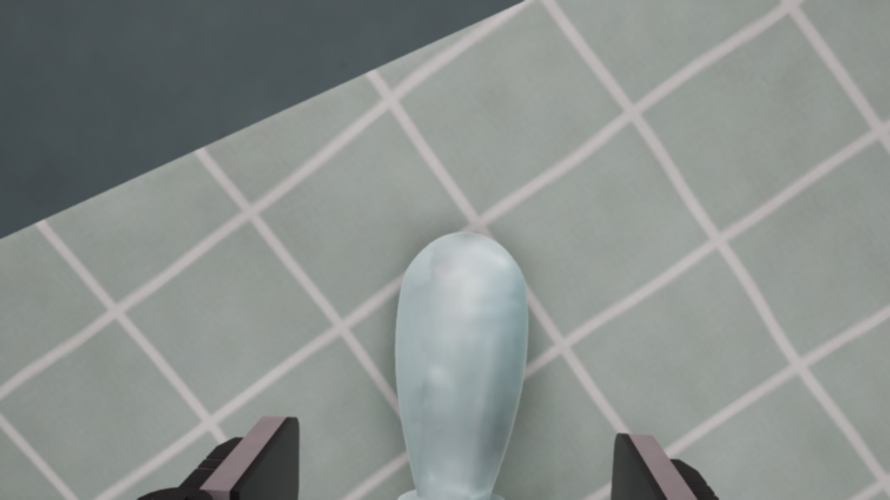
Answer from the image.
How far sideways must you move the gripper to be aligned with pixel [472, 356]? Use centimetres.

right by 0.4 cm

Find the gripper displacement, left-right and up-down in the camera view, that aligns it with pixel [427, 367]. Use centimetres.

left by 0.6 cm, up by 2.0 cm

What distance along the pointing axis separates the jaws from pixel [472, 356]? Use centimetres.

0.7 cm

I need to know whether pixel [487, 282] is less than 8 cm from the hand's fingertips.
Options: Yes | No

Yes

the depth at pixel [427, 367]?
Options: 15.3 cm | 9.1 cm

15.3 cm

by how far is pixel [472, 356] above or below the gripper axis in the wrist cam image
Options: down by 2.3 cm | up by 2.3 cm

up by 2.3 cm

